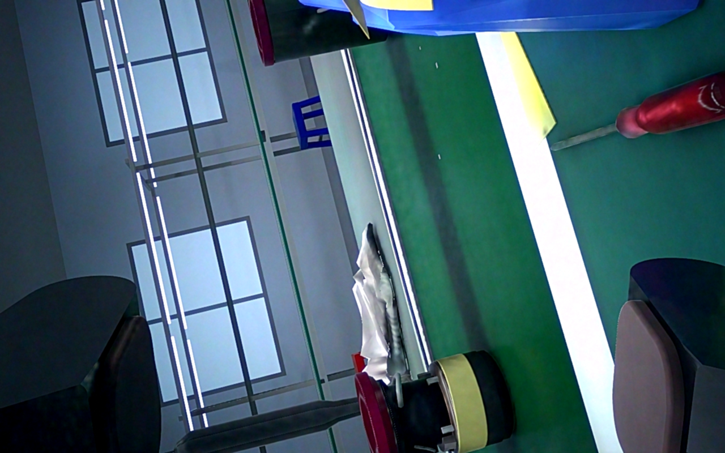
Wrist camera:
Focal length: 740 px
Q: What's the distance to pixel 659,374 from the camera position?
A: 117 mm
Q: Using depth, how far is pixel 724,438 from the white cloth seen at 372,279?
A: 786 mm
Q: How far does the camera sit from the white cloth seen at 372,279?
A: 893 mm
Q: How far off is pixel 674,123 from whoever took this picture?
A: 214 mm
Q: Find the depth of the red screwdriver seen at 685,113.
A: 206 mm
